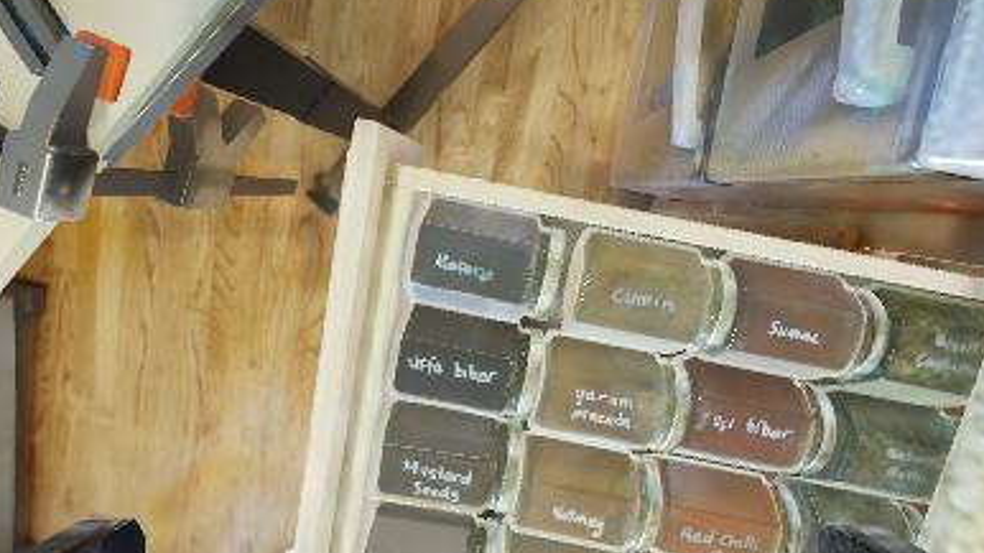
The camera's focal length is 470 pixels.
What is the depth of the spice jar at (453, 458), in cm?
32.3
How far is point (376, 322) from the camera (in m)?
0.297
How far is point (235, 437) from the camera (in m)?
1.231
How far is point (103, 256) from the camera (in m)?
1.159
